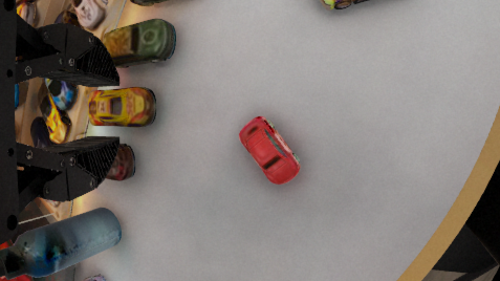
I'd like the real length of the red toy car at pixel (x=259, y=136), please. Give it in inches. 1.6 in
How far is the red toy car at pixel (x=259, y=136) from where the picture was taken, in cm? 14.8 cm
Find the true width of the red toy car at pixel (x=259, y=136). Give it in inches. 0.8 in
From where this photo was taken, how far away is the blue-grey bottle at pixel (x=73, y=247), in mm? 181 mm
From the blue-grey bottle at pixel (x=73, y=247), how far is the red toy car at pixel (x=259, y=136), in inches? 6.6 in
